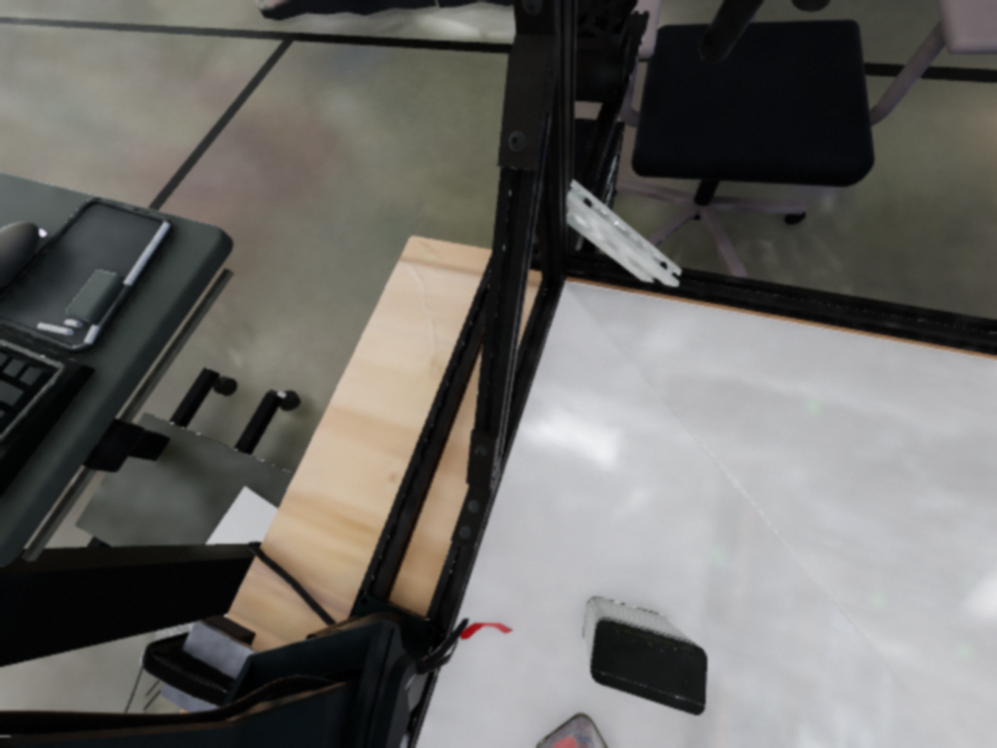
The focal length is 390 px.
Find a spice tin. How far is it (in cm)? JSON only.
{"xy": [636, 638], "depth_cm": 21.4}
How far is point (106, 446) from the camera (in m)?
0.35
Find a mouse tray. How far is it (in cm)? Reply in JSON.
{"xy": [116, 243], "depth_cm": 40.7}
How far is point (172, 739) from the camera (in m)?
0.12
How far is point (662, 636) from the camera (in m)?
0.21
